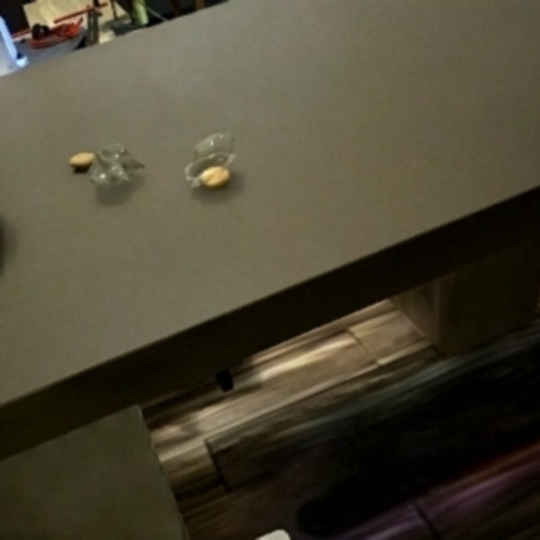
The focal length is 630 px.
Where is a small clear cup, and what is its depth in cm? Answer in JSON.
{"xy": [211, 156], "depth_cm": 48.2}
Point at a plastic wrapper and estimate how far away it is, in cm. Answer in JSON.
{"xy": [124, 166], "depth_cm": 52.9}
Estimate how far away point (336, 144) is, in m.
0.524
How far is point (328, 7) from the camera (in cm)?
80.8
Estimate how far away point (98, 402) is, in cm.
39.1
